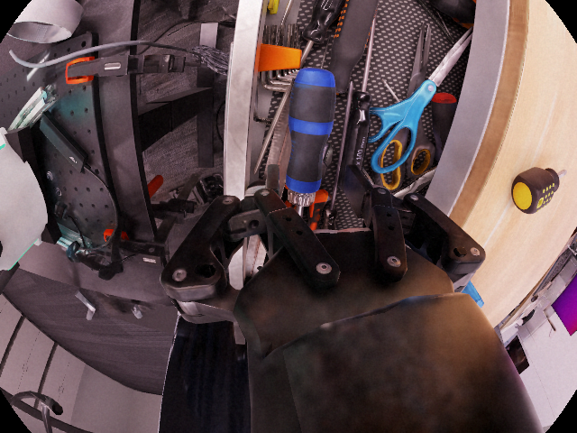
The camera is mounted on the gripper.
line length the light blue scissors at pixel 403,113 to the blue grey screwdriver at pixel 321,105: 9.4 centimeters.
real distance the long black screwdriver at pixel 359,125 to the spot at pixel 446,154: 8.6 centimeters.
the spot at pixel 205,133 → the orange hex key holder at pixel 278,56 length: 81.1 centimeters.
camera depth of the long black screwdriver at pixel 359,125: 19.5 centimeters.
the spot at pixel 446,154 distance to camera: 17.0 centimeters.
dist the spot at pixel 292,286 to the spot at pixel 408,174: 23.4 centimeters.
nearer item, the light blue scissors at pixel 403,113 vs the spot at pixel 408,174: The light blue scissors at pixel 403,113.
